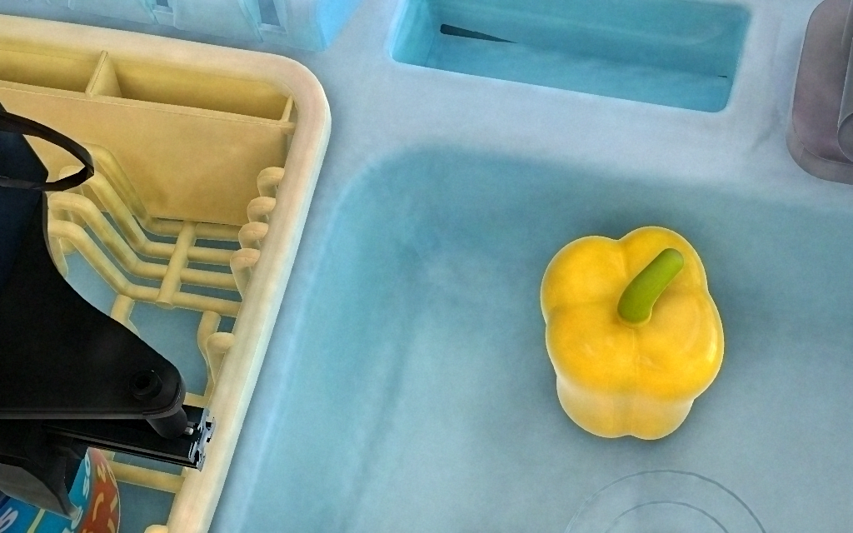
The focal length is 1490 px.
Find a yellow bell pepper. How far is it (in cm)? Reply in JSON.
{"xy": [667, 350], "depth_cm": 36.5}
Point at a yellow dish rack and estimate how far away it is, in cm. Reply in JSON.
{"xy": [218, 107], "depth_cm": 41.5}
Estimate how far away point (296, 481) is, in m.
0.38
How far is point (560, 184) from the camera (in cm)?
39.8
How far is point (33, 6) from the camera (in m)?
0.42
